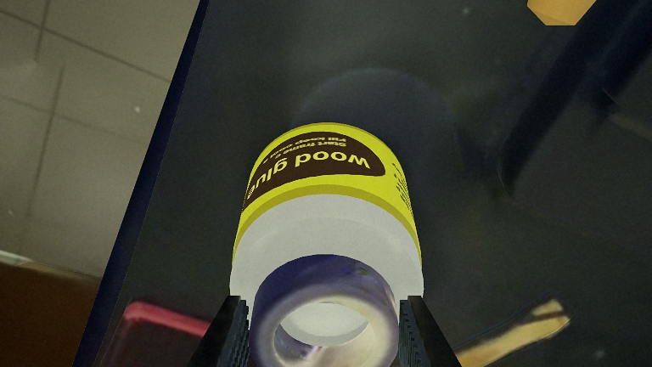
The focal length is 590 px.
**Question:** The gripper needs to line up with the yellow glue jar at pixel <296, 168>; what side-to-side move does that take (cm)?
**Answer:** Left 1.1 centimetres

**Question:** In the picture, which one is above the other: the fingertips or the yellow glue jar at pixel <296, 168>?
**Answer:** The yellow glue jar at pixel <296, 168>

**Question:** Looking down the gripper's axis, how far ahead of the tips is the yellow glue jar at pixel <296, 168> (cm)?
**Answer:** Roughly 3.8 centimetres

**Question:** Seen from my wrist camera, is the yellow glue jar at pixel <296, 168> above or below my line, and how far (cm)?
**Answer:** Up 5.0 centimetres

